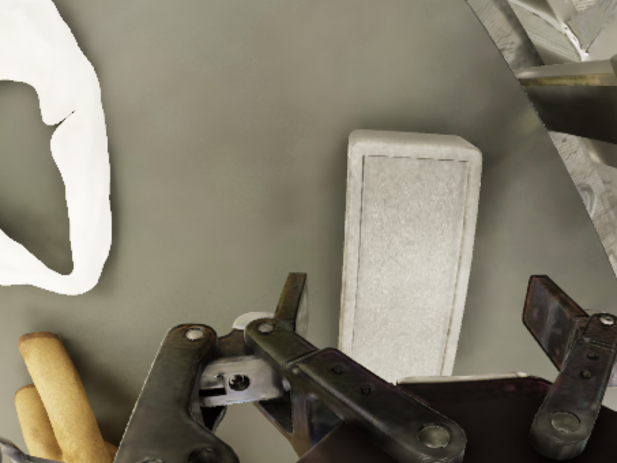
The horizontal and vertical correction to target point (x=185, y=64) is 10 centimeters to the left and 9 centimeters up.
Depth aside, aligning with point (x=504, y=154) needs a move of 4 centimeters to the right and 5 centimeters up.
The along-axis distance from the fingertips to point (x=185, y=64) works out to 3 centimeters.
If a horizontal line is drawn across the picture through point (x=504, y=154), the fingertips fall below it.
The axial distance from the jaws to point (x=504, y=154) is 3 centimeters.
